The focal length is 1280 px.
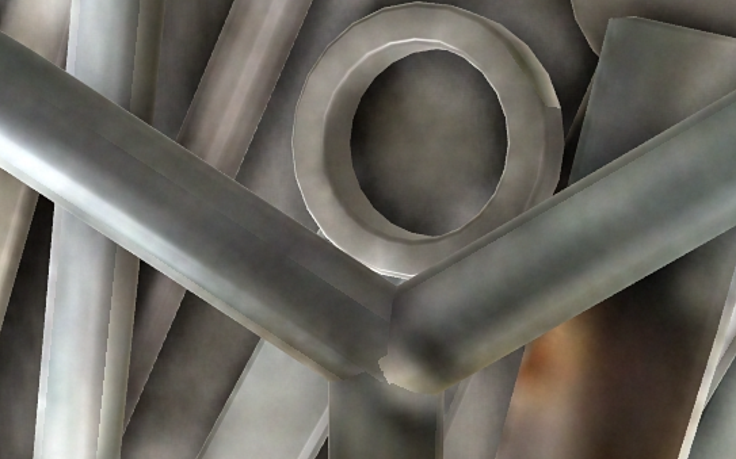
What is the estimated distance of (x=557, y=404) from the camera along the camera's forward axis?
0.351 feet

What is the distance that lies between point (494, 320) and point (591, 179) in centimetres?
1.1

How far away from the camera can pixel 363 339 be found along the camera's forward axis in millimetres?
81

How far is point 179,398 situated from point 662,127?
56mm

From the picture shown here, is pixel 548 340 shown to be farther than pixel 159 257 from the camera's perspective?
Yes

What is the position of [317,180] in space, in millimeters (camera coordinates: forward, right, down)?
(113, -4, -4)

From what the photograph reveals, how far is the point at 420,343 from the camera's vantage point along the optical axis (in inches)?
3.15

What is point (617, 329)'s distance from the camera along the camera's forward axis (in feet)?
0.34

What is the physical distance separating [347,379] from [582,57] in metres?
0.05

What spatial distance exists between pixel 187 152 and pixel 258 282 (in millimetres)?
10

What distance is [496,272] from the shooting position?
0.08 meters

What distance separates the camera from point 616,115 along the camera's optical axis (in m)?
0.10

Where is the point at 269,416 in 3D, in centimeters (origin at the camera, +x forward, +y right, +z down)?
(11.9, -0.9, 1.8)

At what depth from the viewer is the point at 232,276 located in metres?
0.08

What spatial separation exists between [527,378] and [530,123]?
0.071 ft

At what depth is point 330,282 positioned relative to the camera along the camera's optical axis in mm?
81

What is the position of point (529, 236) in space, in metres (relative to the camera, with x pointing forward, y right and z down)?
(0.079, 0.010, 0.000)

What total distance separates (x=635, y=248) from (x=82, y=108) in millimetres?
36

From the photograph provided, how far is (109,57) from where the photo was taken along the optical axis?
107 mm

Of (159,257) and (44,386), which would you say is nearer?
(159,257)
